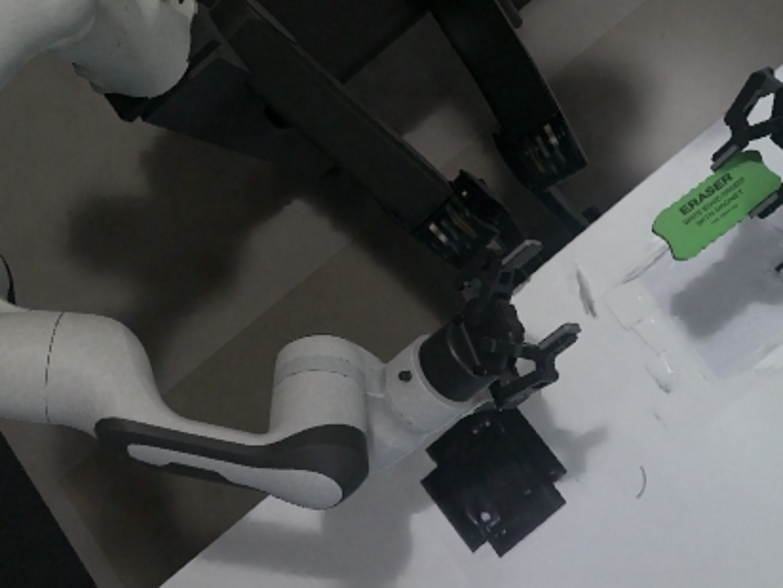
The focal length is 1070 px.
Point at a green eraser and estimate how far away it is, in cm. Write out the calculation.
Position in the image: (747, 176)
Edges: (667, 243), (766, 165)
Span in pixels = √((766 − 667)² + (243 − 165)²) = 126 px
Physical span ≈ 11.8 cm
Depth = focal length × physical span ÷ span in pixels = 1070 × 11.8 ÷ 126 = 100.2 cm
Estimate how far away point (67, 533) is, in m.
2.246
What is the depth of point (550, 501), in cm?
126.1
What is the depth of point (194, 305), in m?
2.201
